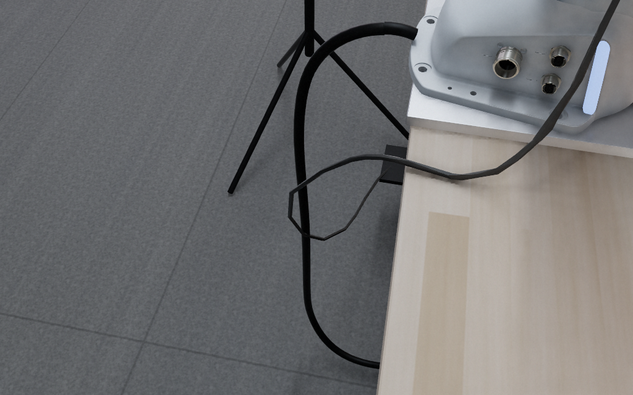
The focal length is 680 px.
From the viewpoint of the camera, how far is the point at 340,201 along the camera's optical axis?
1.591m

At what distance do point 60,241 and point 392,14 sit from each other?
1183 millimetres

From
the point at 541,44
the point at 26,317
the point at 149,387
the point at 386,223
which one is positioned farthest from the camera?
the point at 386,223

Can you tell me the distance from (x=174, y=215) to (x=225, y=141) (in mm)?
262

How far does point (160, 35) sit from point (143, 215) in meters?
0.687

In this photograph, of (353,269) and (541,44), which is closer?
(541,44)

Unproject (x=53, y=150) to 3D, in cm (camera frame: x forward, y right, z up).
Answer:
(169.2, -65.7, 11.7)

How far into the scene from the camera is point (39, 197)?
62.73 inches

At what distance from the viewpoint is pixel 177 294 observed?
1.423 meters

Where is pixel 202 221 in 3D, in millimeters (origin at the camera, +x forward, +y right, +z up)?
(1550, -261, -54)

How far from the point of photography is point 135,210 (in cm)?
157.0

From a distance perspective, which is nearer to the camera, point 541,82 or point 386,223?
point 541,82

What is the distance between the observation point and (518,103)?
62.1 centimetres

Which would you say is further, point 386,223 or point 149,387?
point 386,223

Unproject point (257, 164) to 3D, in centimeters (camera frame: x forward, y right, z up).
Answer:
(166.6, -14.5, 8.1)

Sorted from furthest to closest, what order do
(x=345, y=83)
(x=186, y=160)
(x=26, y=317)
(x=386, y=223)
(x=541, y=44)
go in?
(x=345, y=83) → (x=186, y=160) → (x=386, y=223) → (x=26, y=317) → (x=541, y=44)

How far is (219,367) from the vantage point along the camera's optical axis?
1.316m

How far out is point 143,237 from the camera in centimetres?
151.9

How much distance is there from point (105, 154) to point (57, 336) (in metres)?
0.505

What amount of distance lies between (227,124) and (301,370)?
715mm

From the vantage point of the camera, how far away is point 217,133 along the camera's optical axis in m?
1.735

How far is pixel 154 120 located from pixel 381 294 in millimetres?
770

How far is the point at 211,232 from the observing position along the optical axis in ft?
5.014
